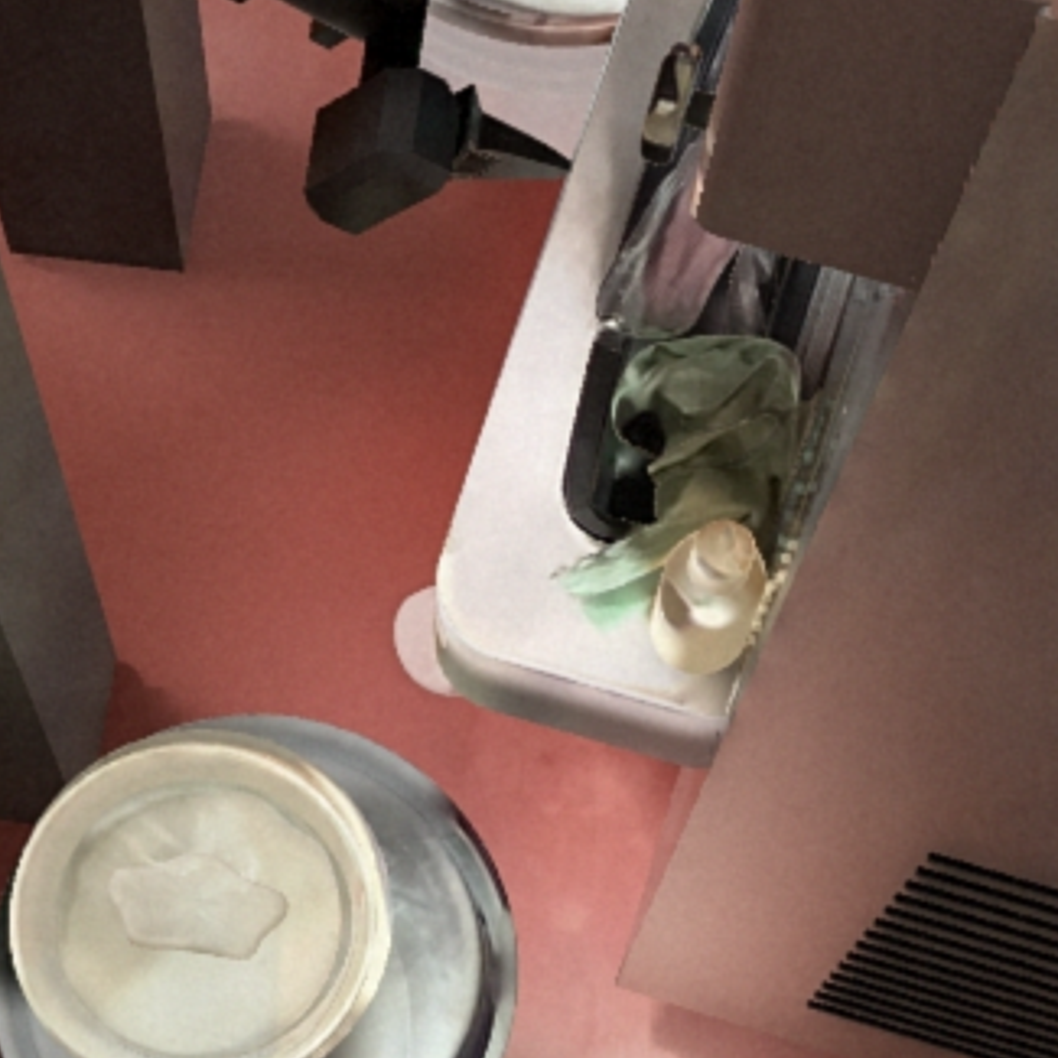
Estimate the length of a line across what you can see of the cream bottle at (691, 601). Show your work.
Real size ≈ 4.4 cm
Endpoints: (657, 590), (751, 622)
Size in pixels = √((751 − 657)² + (622 − 590)²) = 99 px
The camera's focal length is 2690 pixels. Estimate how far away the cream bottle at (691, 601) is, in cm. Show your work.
Depth = focal length × real size ÷ size in pixels = 2690 × 4.4 ÷ 99 = 119.6 cm
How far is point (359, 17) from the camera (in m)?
0.97
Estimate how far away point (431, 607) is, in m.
2.01
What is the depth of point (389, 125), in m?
0.95
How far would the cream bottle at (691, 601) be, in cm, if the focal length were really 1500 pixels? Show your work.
Depth = focal length × real size ÷ size in pixels = 1500 × 4.4 ÷ 99 = 66.7 cm
